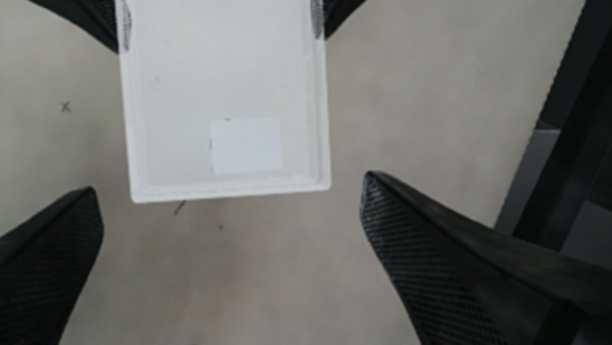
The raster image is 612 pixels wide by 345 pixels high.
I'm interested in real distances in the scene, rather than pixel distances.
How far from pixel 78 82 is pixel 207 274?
0.161m

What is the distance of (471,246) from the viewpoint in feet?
0.267

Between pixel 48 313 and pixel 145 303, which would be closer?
pixel 48 313

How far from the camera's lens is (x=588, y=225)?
48.1 cm

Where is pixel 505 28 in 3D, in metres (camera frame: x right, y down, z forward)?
(0.133, -0.105, 0.254)

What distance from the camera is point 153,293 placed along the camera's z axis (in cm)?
22.7

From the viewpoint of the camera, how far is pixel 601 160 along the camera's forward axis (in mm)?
292

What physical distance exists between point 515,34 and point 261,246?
0.233 m

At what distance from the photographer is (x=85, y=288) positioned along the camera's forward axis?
8.43 inches

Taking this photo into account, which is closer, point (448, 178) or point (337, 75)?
point (337, 75)

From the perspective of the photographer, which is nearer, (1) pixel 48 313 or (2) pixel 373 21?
(1) pixel 48 313

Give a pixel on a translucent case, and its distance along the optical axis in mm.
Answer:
(209, 26), 128 mm

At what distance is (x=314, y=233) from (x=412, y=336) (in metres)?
0.104

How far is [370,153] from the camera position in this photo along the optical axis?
24.7 centimetres

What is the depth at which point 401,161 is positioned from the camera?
9.97 inches

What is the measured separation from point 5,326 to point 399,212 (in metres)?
0.103

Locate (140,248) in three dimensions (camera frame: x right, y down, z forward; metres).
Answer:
(-0.119, 0.052, 0.219)

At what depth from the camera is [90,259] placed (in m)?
0.103
